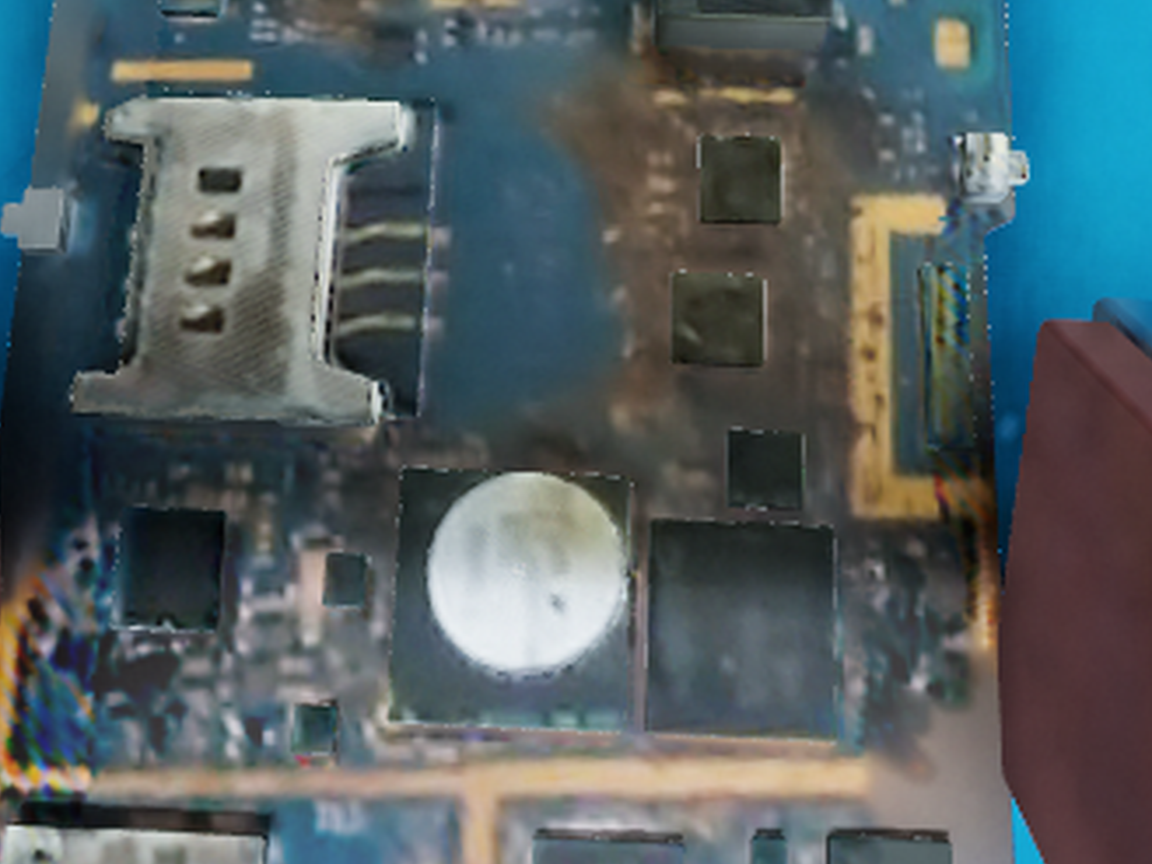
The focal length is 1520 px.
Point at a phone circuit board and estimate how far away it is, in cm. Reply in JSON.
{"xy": [625, 610], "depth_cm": 7.8}
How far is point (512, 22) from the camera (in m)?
0.09
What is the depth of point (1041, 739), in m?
0.07
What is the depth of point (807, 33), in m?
0.08
